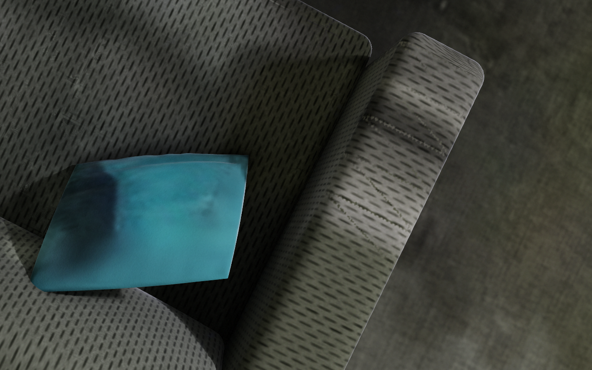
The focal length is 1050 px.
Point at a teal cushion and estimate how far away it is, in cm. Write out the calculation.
Position in the image: (162, 199)
Endpoints: (48, 227), (241, 215)
Size in the image = sqrt((241 - 48)**2 + (227 - 215)**2) = 193 px
Physical size ~ 24.7 cm
Distance from the camera = focal length * physical size / size in the image = 1050 * 24.7 / 193 = 134.4 cm
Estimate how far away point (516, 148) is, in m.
2.023
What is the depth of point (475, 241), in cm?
200.4
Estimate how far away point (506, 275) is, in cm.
200.9
